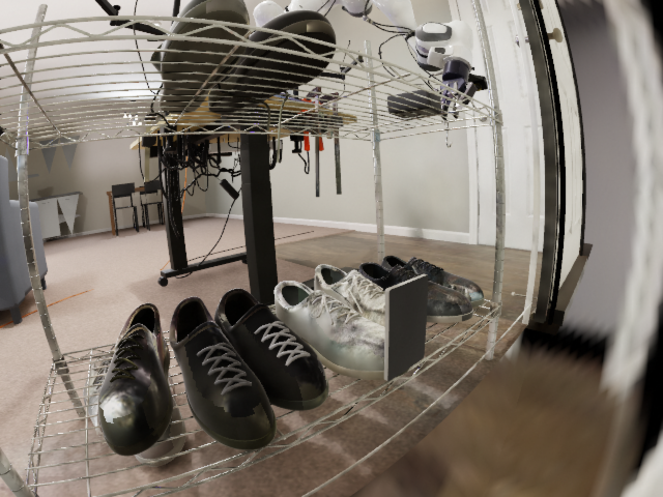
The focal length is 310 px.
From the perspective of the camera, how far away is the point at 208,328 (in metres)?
0.37

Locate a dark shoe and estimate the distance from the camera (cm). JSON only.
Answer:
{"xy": [136, 378], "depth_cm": 29.5}

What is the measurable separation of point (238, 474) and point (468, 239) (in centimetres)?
211.8

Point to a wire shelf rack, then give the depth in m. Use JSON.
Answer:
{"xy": [500, 216], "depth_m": 0.601}

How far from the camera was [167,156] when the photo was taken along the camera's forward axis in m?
1.04

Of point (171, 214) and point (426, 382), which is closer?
point (426, 382)

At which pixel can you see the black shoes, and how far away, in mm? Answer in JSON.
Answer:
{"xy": [205, 347], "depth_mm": 345}

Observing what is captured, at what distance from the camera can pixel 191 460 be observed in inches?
16.02

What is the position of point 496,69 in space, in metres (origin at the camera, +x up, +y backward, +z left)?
(1.224, -1.674, -1.132)

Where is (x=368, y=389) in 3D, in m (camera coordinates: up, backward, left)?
(-0.303, -0.616, -0.079)

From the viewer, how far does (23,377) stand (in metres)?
0.53

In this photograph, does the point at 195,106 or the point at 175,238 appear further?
the point at 175,238

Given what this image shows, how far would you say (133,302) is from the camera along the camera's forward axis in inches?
46.84

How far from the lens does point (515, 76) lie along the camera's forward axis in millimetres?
1583

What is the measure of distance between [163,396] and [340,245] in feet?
6.63

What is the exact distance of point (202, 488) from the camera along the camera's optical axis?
0.35 meters

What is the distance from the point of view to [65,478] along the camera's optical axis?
28.5cm

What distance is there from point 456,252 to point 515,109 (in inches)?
41.35

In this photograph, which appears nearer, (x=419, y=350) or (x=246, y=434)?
(x=246, y=434)

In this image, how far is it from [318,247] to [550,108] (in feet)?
5.90
